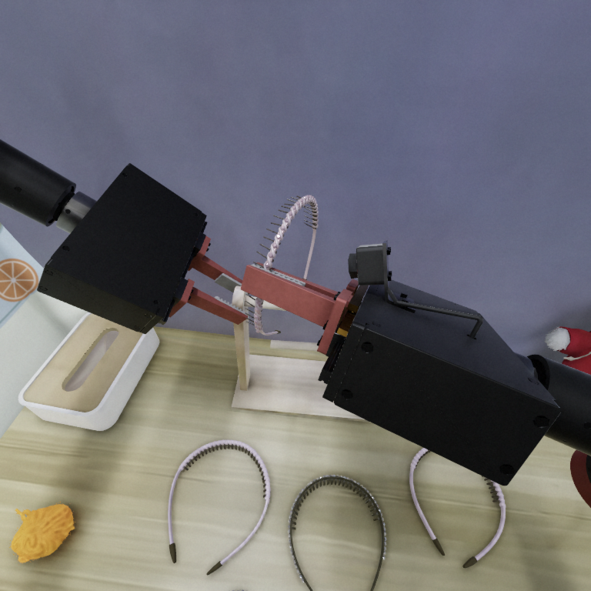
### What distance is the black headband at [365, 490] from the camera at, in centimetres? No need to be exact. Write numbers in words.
forty-two centimetres

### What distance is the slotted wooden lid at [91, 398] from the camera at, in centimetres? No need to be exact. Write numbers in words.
forty-four centimetres

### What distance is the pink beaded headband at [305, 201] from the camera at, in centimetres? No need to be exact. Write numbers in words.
twenty-four centimetres

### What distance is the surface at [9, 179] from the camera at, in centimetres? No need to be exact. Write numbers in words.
twenty-two centimetres

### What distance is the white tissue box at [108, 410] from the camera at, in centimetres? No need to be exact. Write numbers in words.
forty-five centimetres

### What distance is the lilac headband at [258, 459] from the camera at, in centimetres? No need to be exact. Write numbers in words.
forty-four centimetres

